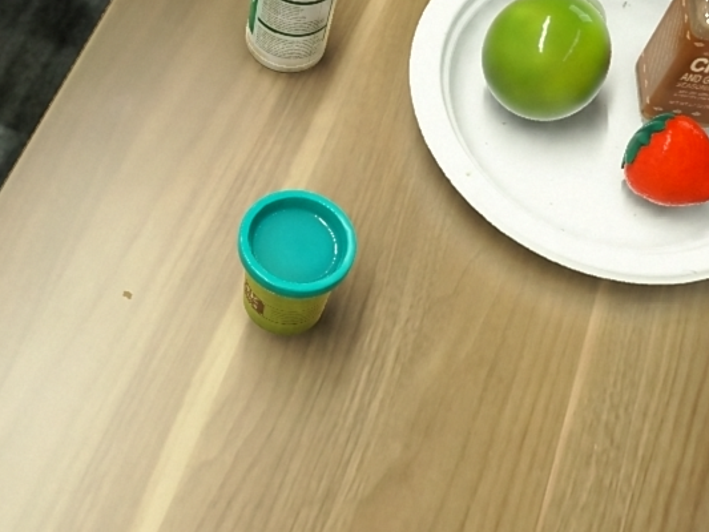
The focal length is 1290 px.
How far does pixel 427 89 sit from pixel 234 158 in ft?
0.34

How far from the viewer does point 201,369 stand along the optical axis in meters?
0.57

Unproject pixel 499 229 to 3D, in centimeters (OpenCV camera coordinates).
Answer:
(6.9, -1.7, 61.4)

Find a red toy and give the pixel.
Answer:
[683, 174]

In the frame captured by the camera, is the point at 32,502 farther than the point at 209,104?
No

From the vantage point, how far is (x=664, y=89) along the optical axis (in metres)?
0.66

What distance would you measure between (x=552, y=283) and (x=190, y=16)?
232mm

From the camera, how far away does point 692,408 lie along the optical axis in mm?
606

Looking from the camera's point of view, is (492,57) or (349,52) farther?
(349,52)

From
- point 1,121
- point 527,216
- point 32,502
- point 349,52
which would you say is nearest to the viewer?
point 32,502

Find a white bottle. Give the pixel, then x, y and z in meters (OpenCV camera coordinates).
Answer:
(272, 33), at (-0.041, -0.114, 0.636)

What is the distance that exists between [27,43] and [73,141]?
140.5 cm

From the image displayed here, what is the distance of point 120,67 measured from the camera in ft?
2.12

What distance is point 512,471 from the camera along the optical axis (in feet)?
1.89

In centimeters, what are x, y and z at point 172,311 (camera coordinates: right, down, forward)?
(-8.2, 2.1, 58.6)

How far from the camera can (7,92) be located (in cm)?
190.3

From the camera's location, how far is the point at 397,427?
1.891ft

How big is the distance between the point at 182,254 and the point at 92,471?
0.11 m

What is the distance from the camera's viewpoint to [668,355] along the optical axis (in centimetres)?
61.8

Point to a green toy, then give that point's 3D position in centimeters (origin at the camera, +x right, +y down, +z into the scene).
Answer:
(555,72), at (9.7, -9.3, 61.9)
